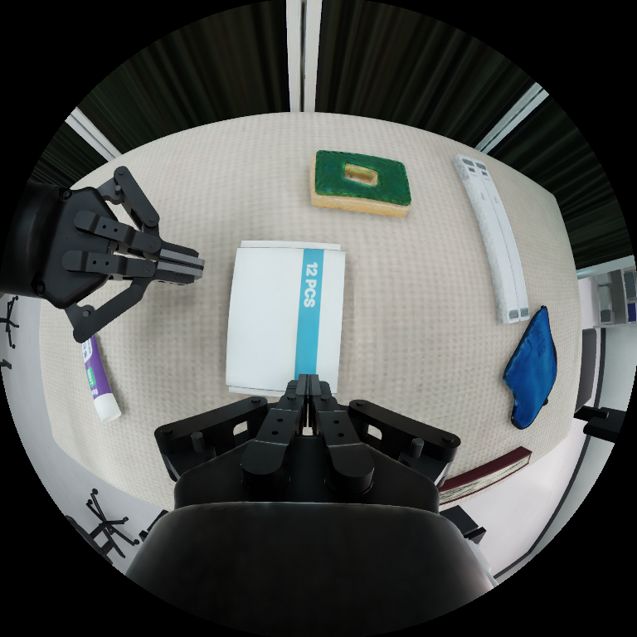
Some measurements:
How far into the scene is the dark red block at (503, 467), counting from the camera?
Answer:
Close to 19.3 centimeters.
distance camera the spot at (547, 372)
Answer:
I'd estimate 20.7 centimeters.
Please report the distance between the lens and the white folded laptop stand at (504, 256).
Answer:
That's 21.7 centimeters.
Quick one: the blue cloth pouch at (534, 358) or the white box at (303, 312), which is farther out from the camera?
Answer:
The blue cloth pouch is further.
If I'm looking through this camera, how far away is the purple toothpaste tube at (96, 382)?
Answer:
The depth is 17.2 centimeters.
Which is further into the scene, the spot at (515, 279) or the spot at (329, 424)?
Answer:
That would be the spot at (515, 279).
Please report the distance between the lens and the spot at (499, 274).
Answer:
The camera is 21.7 centimeters from the spot at (499, 274).
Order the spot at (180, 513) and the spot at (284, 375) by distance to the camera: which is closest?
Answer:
I'd say the spot at (180, 513).
